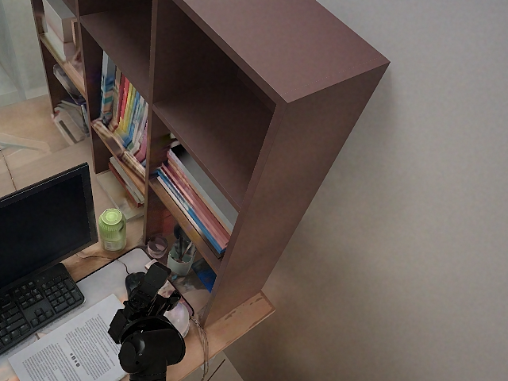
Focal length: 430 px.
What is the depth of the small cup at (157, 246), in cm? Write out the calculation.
Real span ≈ 7.5 cm
Opposite edges: (157, 234), (157, 258)
Span in pixels = 258 - 234 = 24 px
Distance = focal length * real span / span in pixels = 430 * 7.5 / 24 = 134.4 cm
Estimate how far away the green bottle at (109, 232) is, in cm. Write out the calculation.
Real span ≈ 7.7 cm
Opposite edges: (99, 232), (126, 232)
Span in pixels = 126 - 99 = 27 px
Distance = focal length * real span / span in pixels = 430 * 7.7 / 27 = 122.6 cm
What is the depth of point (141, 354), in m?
0.84
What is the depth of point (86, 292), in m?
1.27
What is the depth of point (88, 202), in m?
1.14
